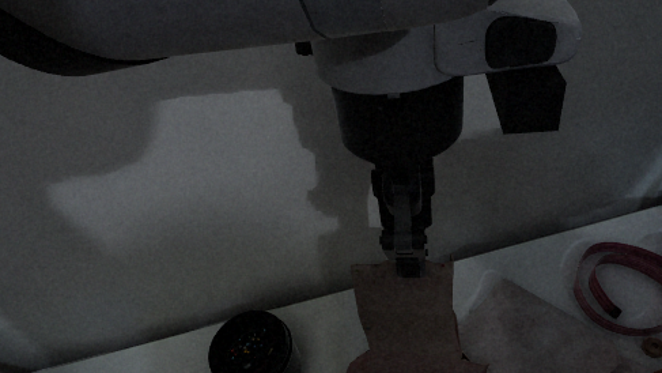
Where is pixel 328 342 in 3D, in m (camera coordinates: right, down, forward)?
(-0.003, 0.185, 0.525)

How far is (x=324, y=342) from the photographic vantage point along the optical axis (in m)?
0.526

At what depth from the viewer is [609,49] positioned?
0.403 meters

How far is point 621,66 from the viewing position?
41.8cm

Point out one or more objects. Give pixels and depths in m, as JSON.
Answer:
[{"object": "small brown disc", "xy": [651, 349], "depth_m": 0.445}, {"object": "pink measuring tape", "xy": [638, 259], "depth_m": 0.512}, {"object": "black jar", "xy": [286, 370], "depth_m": 0.461}]

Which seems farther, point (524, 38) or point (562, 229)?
point (562, 229)

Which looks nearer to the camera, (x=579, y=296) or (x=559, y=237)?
(x=579, y=296)

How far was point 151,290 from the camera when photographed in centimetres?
50.7

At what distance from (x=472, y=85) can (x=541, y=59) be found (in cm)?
20.4

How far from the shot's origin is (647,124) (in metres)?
0.477

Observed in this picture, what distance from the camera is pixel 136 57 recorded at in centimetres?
14.0

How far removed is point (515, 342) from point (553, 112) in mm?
353

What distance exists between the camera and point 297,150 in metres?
0.414

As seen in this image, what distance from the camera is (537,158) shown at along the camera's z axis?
0.481 metres

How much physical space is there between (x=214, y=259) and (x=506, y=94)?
1.239ft

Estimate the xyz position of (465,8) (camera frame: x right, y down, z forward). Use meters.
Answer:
(0.035, -0.046, 0.114)

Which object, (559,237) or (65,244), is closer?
(65,244)

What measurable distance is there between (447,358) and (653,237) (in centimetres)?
33.2
